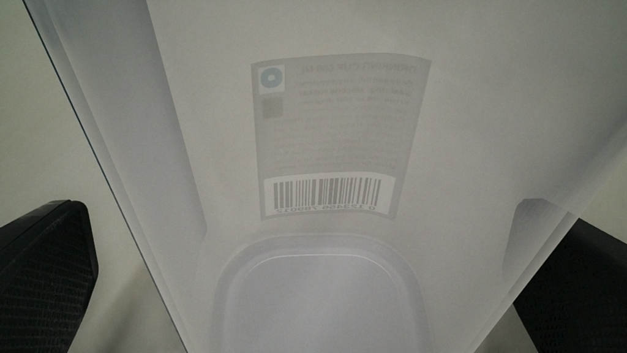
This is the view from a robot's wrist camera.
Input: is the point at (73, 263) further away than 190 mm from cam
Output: no
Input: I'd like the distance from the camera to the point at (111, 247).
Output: approx. 158 mm
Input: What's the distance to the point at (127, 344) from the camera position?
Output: approx. 138 mm
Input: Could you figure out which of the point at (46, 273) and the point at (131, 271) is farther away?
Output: the point at (131, 271)
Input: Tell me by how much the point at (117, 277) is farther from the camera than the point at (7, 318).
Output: approx. 63 mm
